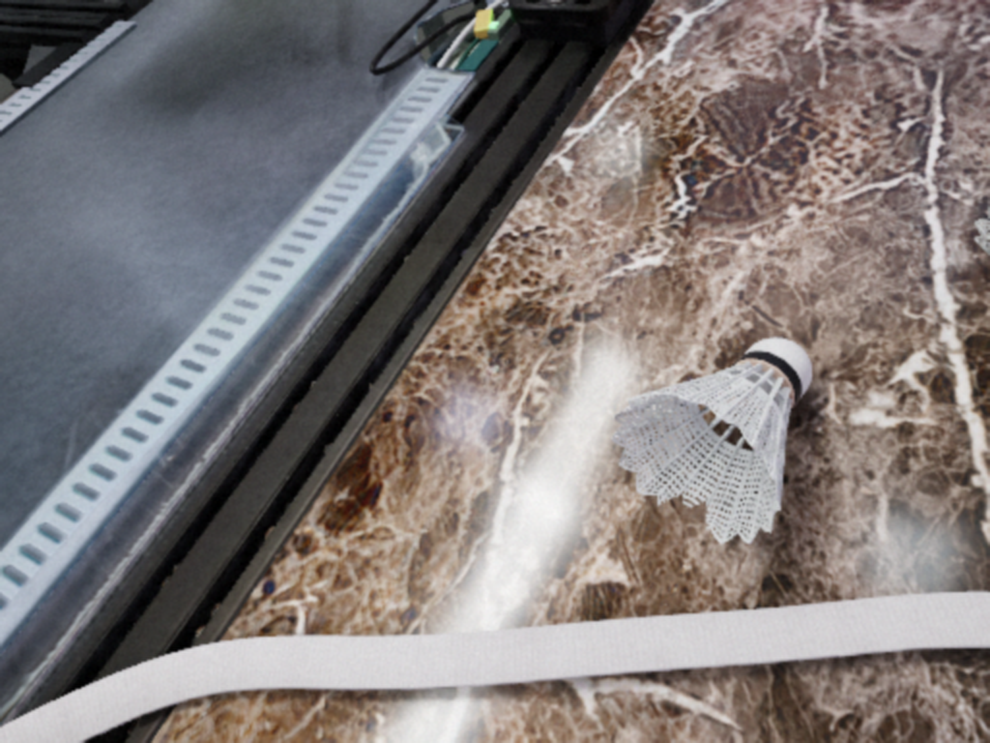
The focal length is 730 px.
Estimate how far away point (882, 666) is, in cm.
22.5
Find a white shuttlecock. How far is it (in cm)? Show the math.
Pixel: (776, 366)
Endpoints: (699, 377), (766, 531)
Apparent size = √((766 - 699)² + (531 - 377)²) = 168 px
Physical size ≈ 5.6 cm
Distance = focal length · physical size / apparent size = 730 · 5.6 / 168 = 24.3 cm
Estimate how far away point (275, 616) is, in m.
0.283
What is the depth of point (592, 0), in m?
0.458
